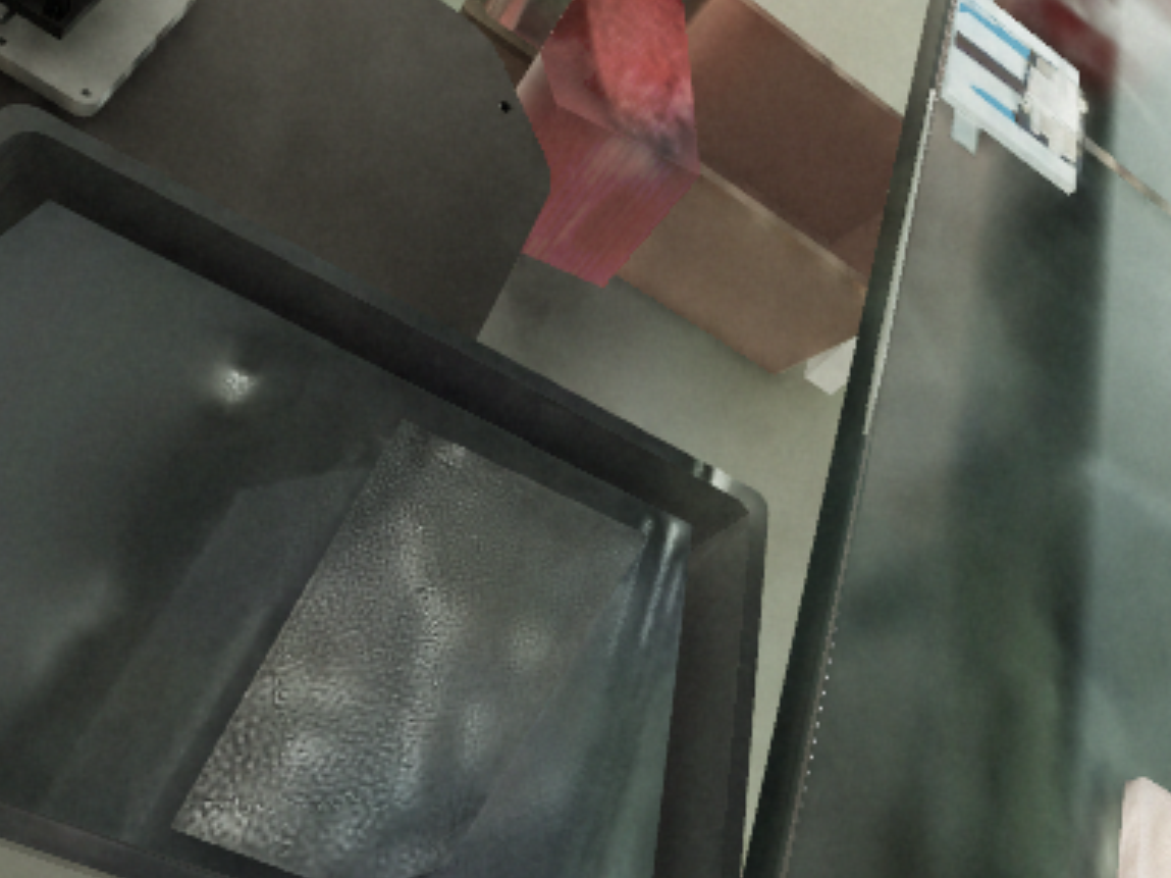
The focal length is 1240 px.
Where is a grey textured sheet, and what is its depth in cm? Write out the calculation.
Position in the image: (386, 699)
Edge pixels: (290, 613), (519, 744)
Size in pixels = √((519 - 290)² + (744 - 613)²) = 264 px
Actual size ≈ 11.9 cm
Depth = focal length · actual size / size in pixels = 1240 · 11.9 / 264 = 55.9 cm
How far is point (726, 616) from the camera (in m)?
0.696
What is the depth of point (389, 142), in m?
1.060
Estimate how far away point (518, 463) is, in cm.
67.8
